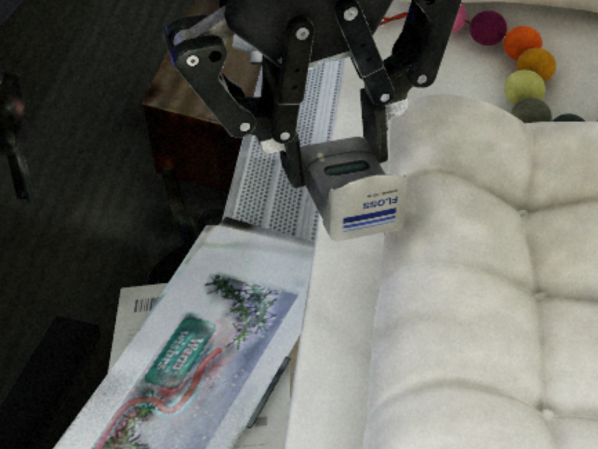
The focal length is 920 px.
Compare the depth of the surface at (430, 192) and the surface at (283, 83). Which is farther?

surface at (430, 192)

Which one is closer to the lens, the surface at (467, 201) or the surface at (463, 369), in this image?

surface at (463, 369)

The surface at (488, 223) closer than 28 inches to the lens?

Yes.

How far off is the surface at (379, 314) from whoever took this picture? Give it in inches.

17.9

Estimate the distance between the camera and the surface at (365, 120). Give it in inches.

18.9

